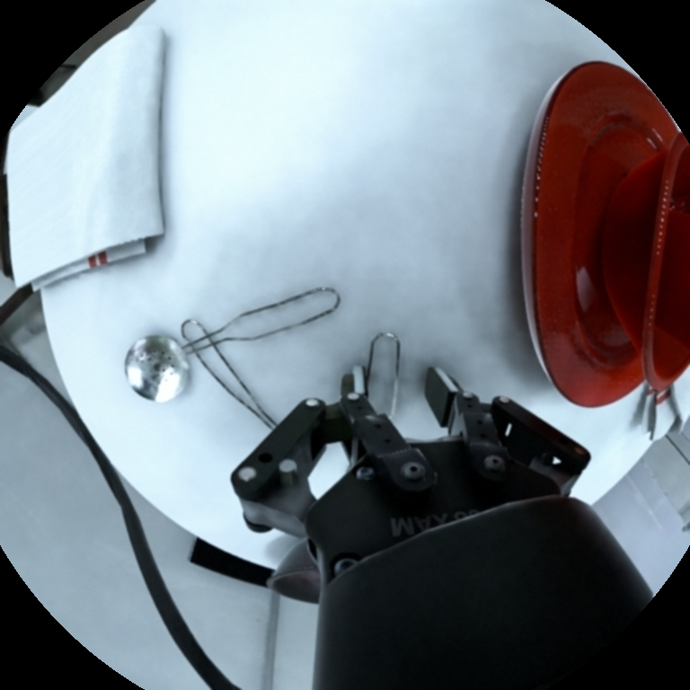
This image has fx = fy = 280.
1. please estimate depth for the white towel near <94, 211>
0.083 metres.
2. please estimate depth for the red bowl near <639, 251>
0.070 metres.
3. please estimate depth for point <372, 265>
0.138 metres.
